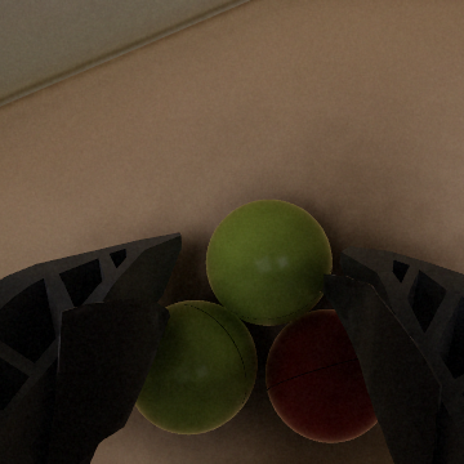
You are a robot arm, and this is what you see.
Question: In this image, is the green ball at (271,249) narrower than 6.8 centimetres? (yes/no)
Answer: Yes.

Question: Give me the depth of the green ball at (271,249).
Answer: Roughly 11.3 centimetres.

